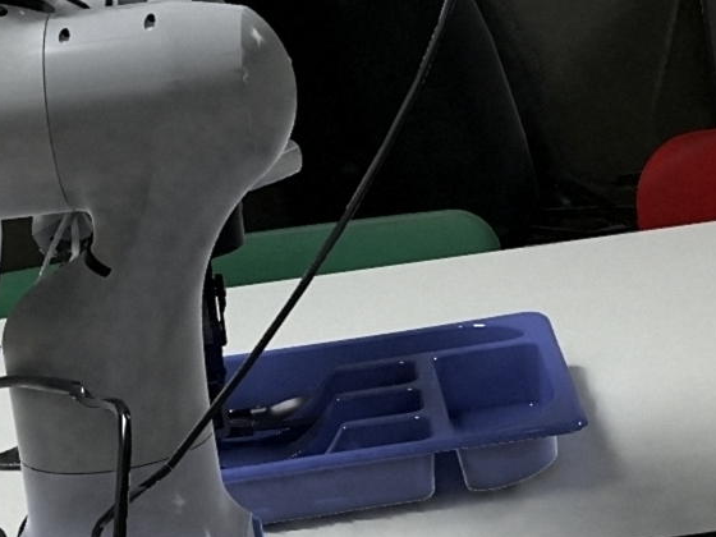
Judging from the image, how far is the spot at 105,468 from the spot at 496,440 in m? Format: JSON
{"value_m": 0.52}
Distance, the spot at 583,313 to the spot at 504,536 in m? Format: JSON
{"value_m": 0.50}
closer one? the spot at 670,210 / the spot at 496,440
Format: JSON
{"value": "spot at 496,440"}
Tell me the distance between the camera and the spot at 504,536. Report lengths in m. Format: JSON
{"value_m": 3.20}
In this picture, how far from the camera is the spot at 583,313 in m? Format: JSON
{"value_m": 3.67}
